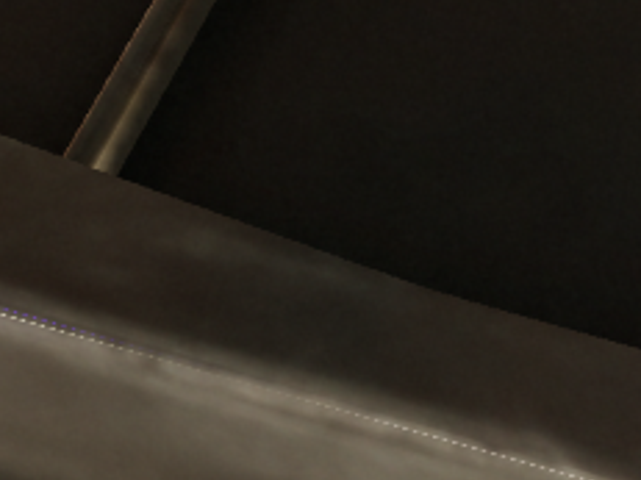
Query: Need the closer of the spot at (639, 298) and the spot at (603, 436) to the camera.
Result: the spot at (603, 436)
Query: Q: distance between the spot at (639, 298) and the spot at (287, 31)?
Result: about 9.3 cm
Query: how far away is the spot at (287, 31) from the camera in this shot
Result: about 43.7 cm
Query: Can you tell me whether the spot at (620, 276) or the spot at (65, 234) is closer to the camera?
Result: the spot at (65, 234)
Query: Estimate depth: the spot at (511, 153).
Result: about 41.6 cm
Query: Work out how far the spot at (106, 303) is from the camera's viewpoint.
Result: about 29.3 cm
